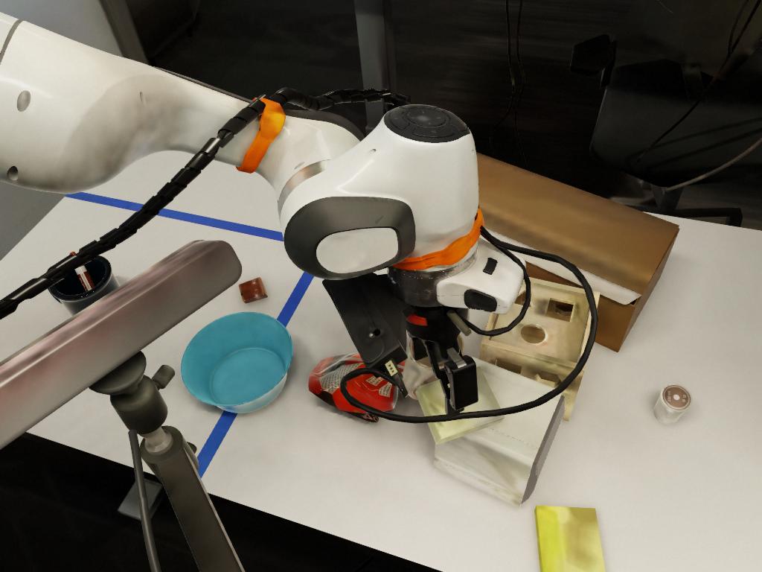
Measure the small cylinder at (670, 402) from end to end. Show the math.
True span ≈ 6.1 cm
Edges: (656, 417), (686, 388)
Span in pixels = √((686 - 656)² + (417 - 388)²) = 42 px
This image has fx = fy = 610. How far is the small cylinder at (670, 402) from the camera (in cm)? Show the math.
Depth = focal length × true span / span in pixels = 610 × 6.1 / 42 = 88.6 cm
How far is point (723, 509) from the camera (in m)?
0.809
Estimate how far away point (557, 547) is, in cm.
77.9
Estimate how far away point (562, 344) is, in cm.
83.8
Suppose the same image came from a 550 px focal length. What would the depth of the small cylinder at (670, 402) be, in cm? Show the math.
Depth = focal length × true span / span in pixels = 550 × 6.1 / 42 = 79.9 cm
